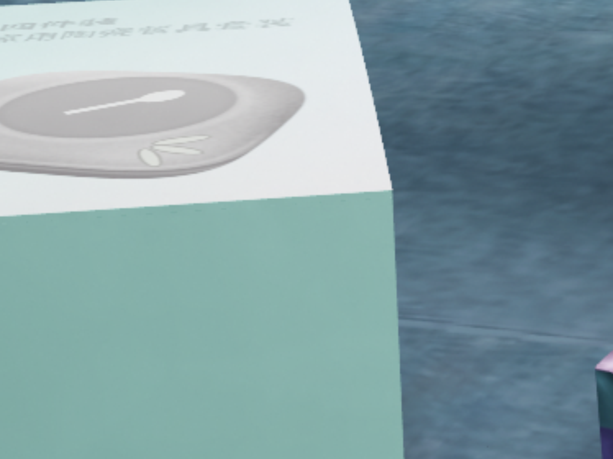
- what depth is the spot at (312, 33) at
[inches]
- ~32.6 in
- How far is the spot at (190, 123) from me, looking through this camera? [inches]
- ~30.2 in
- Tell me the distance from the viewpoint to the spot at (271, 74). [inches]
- ~31.4 in
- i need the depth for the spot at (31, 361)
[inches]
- ~28.9 in
